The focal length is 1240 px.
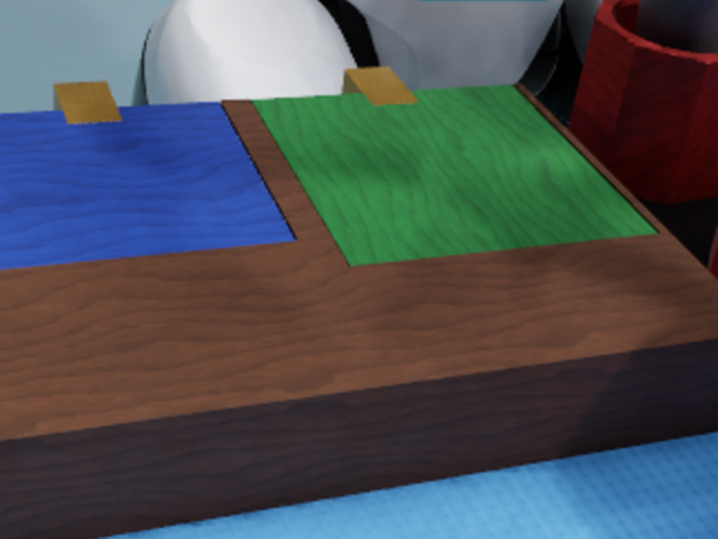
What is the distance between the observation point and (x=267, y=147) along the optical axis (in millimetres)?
348

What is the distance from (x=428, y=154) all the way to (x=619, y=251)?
6.4 cm

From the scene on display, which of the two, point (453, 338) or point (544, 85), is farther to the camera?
point (544, 85)

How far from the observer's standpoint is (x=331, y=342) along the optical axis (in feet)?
0.91

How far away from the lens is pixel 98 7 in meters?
1.37

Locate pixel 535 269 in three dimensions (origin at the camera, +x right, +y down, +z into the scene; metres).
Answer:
(0.044, 0.000, 0.313)

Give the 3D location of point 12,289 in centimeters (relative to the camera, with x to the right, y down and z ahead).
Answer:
(-7.9, 0.5, 27.9)

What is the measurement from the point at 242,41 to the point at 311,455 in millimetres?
304

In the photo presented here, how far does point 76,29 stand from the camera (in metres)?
1.32

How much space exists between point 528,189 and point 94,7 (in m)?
1.11

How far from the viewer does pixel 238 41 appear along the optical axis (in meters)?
0.54

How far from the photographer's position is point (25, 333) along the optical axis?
26.7 cm

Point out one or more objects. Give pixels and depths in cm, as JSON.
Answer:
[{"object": "box", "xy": [216, 347], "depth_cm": 27.2}]

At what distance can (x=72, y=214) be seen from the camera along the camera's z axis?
1.011 feet

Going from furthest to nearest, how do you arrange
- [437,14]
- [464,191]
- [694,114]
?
[437,14], [694,114], [464,191]

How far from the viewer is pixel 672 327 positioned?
0.984 ft

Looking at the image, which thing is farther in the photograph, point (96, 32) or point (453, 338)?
point (96, 32)

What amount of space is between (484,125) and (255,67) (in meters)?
0.18
